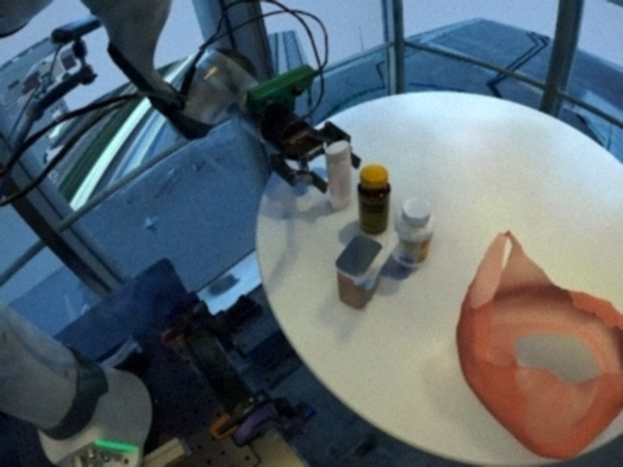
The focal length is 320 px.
(1) Length of the straight line joining the slim pale bottle at column 341, row 198 and the white pill bottle at column 413, row 243? (in millimetres) Tell me briefly.
Solution: I'd say 162 millimetres.
(2) Length of the straight line joining the orange plastic bag at column 565, row 420 and the point at column 274, row 191? (in millimetres) Tell me briefly.
Solution: I'd say 575 millimetres.
(3) Length of the straight line joining the point at column 334, row 339 and the point at column 172, row 373? (in millimetres) Tell me briefly.
Solution: I'd say 265 millimetres.
(4) Length of the straight line joining the point at column 122, row 403 and the point at column 382, row 459? (in millimetres) Tell me briefly.
Solution: I'd say 1168 millimetres.
(5) Length of the straight line joining the point at column 510, row 449 and the point at column 265, row 345? (in millimetres) Tell me briefly.
Solution: I'd say 1239 millimetres.
(6) camera to the slim pale bottle at column 341, row 198 distance pls
(in millimetres) Tell me briefly.
Solution: Roughly 531 millimetres.
(7) Which is farther away in this picture, the point at column 334, row 339 or the point at column 265, row 345? Tell me briefly.
Solution: My answer is the point at column 265, row 345.
(8) the white pill bottle at column 413, row 243 vs the point at column 274, row 191, which is further away
Tell me briefly.
Solution: Looks like the point at column 274, row 191.
